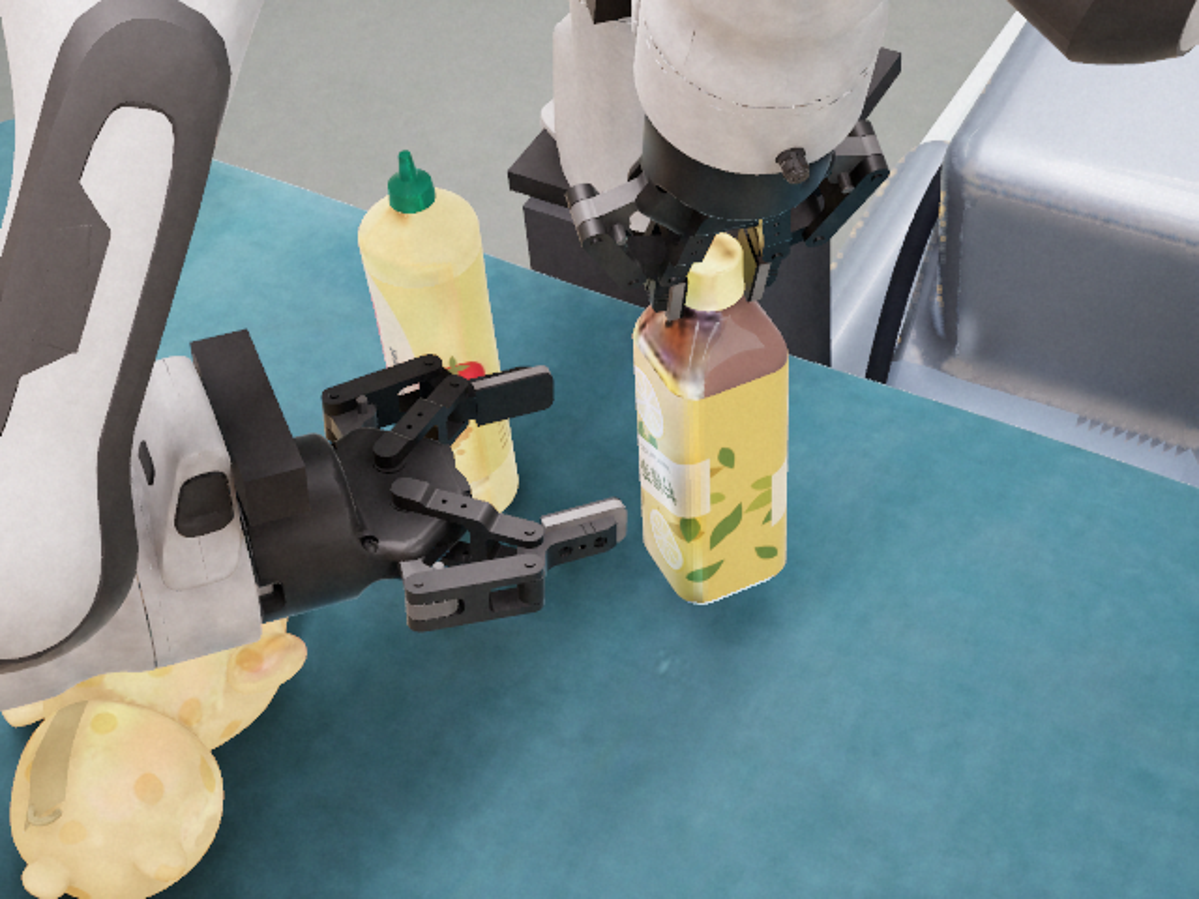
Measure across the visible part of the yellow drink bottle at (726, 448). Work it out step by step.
Actual size ≈ 7.3 cm
Opposite edges: (639, 453), (786, 446)
Size in the image = √((786 - 639)² + (453 - 446)²) = 147 px
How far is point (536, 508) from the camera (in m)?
1.23
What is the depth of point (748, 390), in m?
1.02
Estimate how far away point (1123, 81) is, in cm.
138.5
